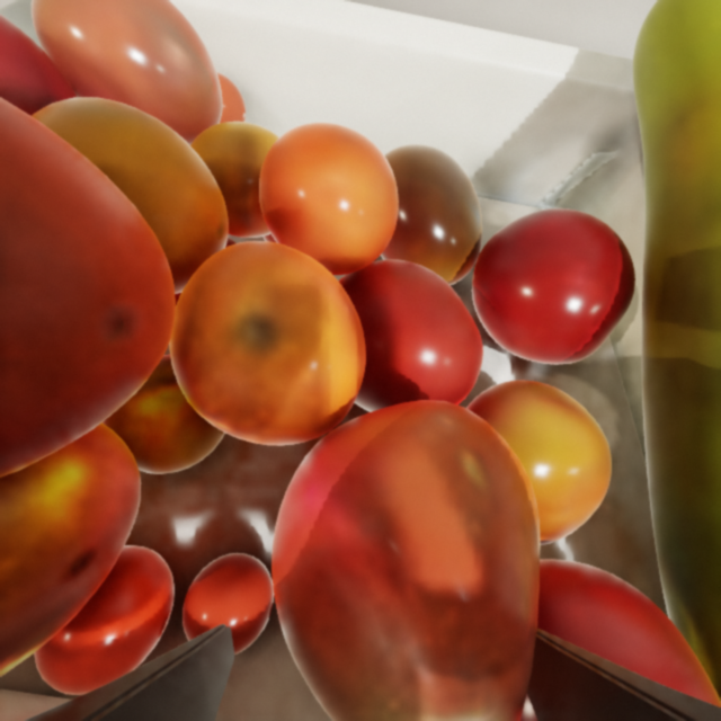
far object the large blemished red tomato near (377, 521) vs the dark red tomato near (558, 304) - The dark red tomato.
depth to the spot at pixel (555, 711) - 68 mm.
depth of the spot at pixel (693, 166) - 140 mm.
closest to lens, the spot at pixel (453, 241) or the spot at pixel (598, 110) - The spot at pixel (453, 241).
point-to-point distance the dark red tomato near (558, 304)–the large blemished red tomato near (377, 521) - 140 mm.
